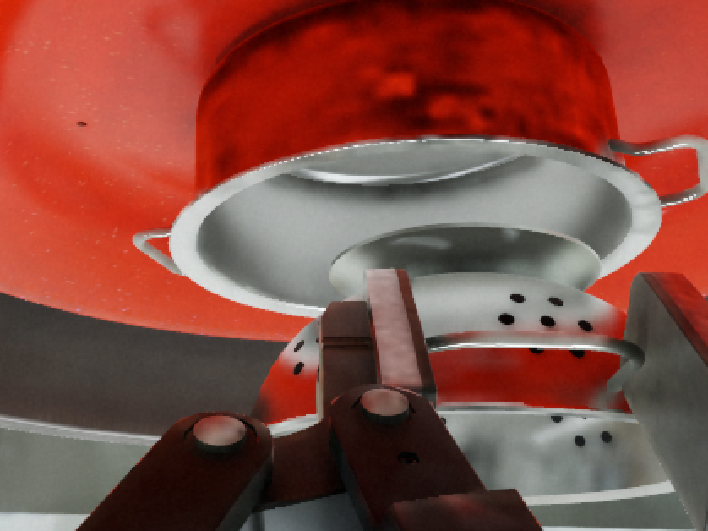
Distance of the container located at <443, 109> from the gripper fingertips? (in centimetres) Number only. 4.0
